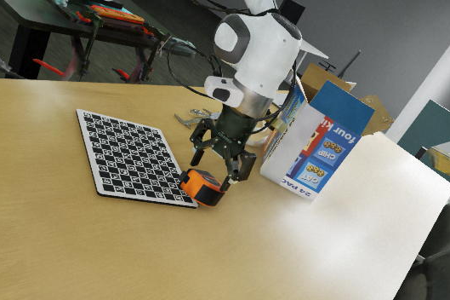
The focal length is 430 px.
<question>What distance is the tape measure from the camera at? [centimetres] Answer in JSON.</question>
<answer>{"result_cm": 86.7}</answer>
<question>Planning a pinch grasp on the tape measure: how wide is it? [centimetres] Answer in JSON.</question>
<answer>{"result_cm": 9.8}</answer>
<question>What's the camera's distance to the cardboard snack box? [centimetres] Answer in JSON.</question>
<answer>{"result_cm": 109.1}</answer>
